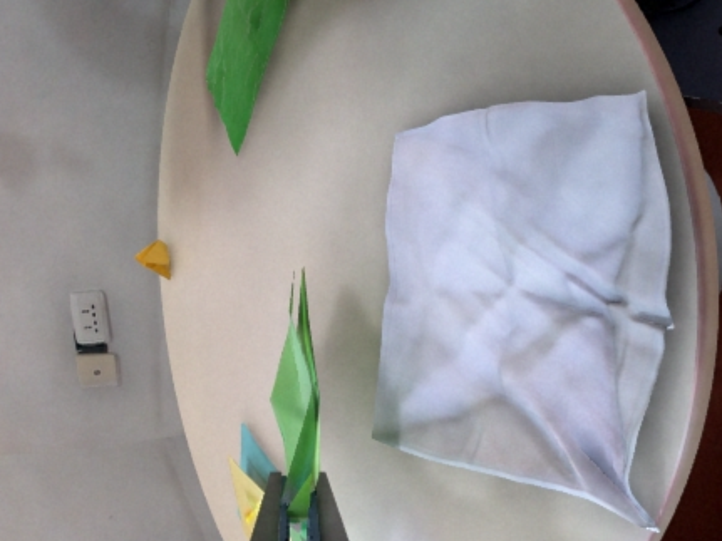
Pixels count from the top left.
Q: Find the depth of the spot at (468, 506). Measure in cm. Reply in plain English.
A: I'd say 22.1 centimeters.
Q: The green sheet near (242, 17) further away than the white creased sheet near (501, 237)?
A: yes
Q: Tell which is farther away: the spot at (523, 196) or the white socket near (81, 302). Reply in plain English.
A: the white socket near (81, 302)
Q: which one closer to camera, the spot at (521, 528) or the spot at (317, 49)? Reply in plain English.
A: The spot at (521, 528) sits closer.
Q: What distance separates the spot at (505, 334) from the camera, in cm? Reply in plain English.
A: I'd estimate 19.7 centimeters.
Q: Determine whether the spot at (506, 459) or the spot at (377, 409) is closer to the camera. Reply in plain English.
A: The spot at (506, 459).
